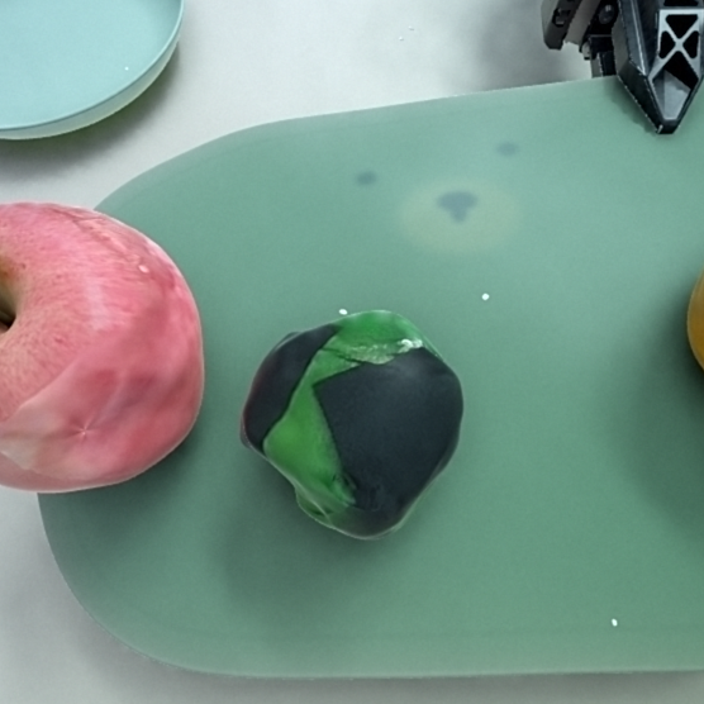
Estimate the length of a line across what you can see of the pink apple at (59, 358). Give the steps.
Real size ≈ 6.8 cm
Opposite edges: (59, 203), (59, 492)
Apparent size = 492 - 203 = 289 px
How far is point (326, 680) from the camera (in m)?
0.16
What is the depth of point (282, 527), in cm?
12.9
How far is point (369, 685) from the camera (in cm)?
16.1
